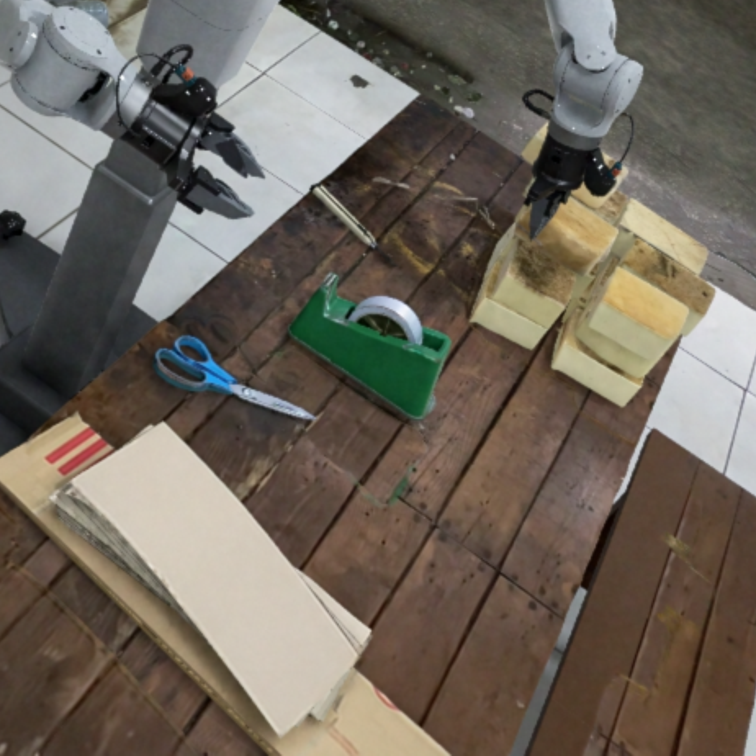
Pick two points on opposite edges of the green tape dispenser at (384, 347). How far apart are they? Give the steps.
Actual size ~ 19.4 cm
Opposite edges: (309, 297), (436, 382)
Apparent size = sqrt((436 - 309)**2 + (382 - 297)**2) = 153 px
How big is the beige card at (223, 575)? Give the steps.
Actual size ~ 32.1 cm
Opposite edges: (120, 448), (323, 697)
Apparent size = sqrt((323 - 120)**2 + (697 - 448)**2) = 321 px
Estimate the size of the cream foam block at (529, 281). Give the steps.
Actual size ~ 11.6 cm
Opposite edges: (500, 265), (568, 302)
Apparent size = sqrt((568 - 500)**2 + (302 - 265)**2) = 77 px
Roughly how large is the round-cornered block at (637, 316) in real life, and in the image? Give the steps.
Actual size ~ 11.9 cm
Opposite edges: (598, 293), (675, 338)
Apparent size = sqrt((675 - 598)**2 + (338 - 293)**2) = 89 px
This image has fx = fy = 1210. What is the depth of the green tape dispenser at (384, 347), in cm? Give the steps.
Depth = focal length * actual size / apparent size = 1210 * 19.4 / 153 = 153.4 cm
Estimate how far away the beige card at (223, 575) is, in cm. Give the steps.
Depth = focal length * actual size / apparent size = 1210 * 32.1 / 321 = 121.0 cm
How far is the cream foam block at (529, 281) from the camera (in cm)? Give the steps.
Depth = focal length * actual size / apparent size = 1210 * 11.6 / 77 = 182.3 cm
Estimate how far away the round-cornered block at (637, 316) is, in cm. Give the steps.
Depth = focal length * actual size / apparent size = 1210 * 11.9 / 89 = 161.8 cm
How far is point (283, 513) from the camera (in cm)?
138.0
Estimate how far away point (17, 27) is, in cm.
127.1
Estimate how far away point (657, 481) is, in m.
2.15
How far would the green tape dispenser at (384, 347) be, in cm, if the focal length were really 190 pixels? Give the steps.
Depth = focal length * actual size / apparent size = 190 * 19.4 / 153 = 24.1 cm
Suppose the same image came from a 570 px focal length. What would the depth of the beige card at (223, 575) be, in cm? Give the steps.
Depth = focal length * actual size / apparent size = 570 * 32.1 / 321 = 57.0 cm
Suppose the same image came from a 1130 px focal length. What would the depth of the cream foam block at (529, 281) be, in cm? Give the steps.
Depth = focal length * actual size / apparent size = 1130 * 11.6 / 77 = 170.2 cm
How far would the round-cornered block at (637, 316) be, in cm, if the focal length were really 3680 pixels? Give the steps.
Depth = focal length * actual size / apparent size = 3680 * 11.9 / 89 = 492.0 cm
